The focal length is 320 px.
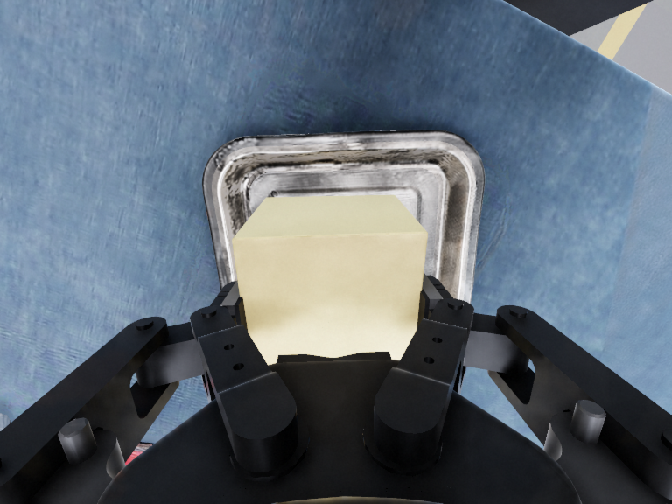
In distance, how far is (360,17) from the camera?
0.650ft

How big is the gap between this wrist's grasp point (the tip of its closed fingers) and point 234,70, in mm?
157

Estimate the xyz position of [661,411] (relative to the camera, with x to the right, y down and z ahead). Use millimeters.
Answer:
(67, 33, 66)

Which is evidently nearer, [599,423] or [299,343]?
[599,423]

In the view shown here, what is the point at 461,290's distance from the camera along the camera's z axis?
24.1 cm

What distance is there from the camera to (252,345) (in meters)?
0.082

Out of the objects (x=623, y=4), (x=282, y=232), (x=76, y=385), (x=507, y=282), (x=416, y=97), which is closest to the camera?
(x=76, y=385)

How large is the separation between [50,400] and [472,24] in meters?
0.264

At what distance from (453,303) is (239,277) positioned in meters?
0.076

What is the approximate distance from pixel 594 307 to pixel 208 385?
31.2cm

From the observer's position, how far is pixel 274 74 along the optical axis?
20.8 cm

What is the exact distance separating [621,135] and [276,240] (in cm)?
25.9

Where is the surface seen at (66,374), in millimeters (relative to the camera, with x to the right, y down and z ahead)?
(-240, 109, 285)

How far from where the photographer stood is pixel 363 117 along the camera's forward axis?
21.8cm

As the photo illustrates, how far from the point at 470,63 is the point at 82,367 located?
0.249 meters

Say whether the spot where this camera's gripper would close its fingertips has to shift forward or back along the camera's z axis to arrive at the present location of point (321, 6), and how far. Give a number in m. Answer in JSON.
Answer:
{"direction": "forward", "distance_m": 0.042}

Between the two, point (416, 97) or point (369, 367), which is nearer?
point (369, 367)

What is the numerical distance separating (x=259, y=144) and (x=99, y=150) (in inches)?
4.63

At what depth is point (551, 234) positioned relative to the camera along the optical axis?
0.248 metres

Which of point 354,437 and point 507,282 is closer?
point 354,437

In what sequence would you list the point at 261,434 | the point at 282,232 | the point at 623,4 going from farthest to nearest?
the point at 623,4
the point at 282,232
the point at 261,434

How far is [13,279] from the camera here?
0.254m

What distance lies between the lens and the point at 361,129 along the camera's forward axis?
0.723ft

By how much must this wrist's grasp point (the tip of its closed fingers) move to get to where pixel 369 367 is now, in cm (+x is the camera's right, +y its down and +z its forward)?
(1.0, 1.3, -7.2)

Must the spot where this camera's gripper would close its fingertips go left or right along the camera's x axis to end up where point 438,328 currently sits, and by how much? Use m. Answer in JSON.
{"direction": "right", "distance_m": 0.030}

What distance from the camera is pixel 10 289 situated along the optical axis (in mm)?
257

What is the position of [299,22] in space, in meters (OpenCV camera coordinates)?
(-0.023, -0.142, 0.199)
